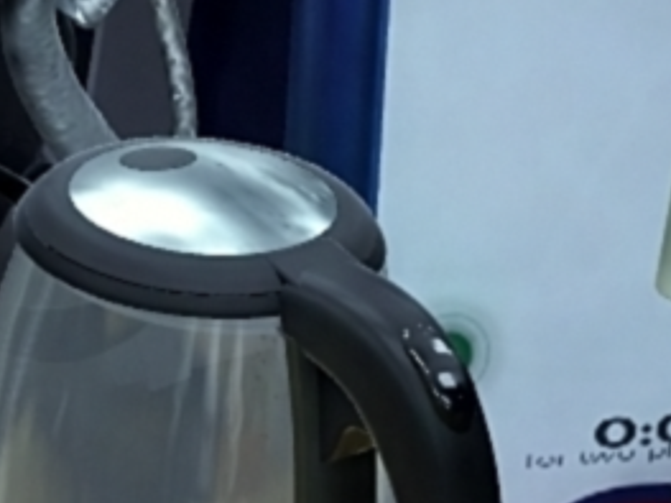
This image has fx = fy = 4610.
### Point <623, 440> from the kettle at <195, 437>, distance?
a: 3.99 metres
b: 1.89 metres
b

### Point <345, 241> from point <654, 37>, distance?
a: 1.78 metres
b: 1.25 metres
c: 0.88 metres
a

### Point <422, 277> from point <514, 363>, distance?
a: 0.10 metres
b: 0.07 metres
a

